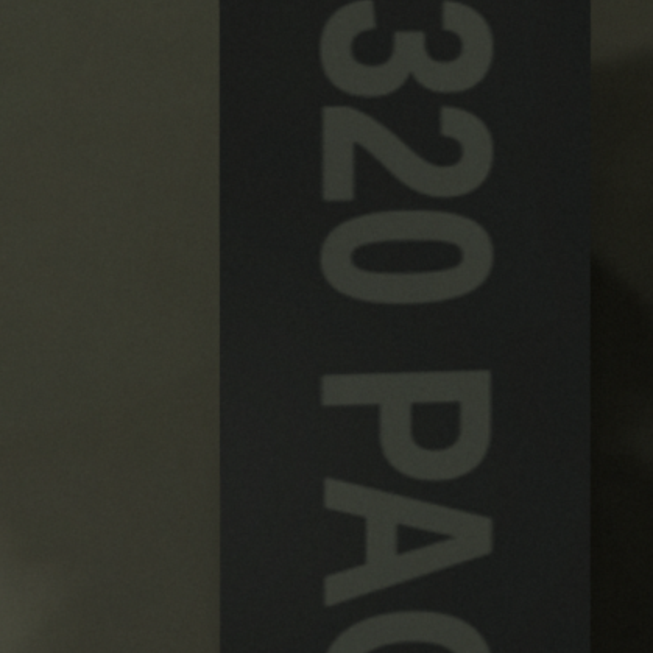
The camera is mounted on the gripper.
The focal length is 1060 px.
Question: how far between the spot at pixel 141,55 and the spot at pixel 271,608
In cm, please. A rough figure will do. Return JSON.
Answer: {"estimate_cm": 15}

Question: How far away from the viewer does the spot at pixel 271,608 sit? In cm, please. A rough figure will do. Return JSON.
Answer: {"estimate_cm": 8}

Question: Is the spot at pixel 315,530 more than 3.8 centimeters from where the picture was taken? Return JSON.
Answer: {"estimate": true}

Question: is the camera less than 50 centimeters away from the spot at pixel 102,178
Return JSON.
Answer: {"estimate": true}

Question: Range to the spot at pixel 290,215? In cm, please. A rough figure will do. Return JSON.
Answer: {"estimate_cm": 8}

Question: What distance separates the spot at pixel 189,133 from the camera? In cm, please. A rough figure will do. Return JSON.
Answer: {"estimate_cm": 20}

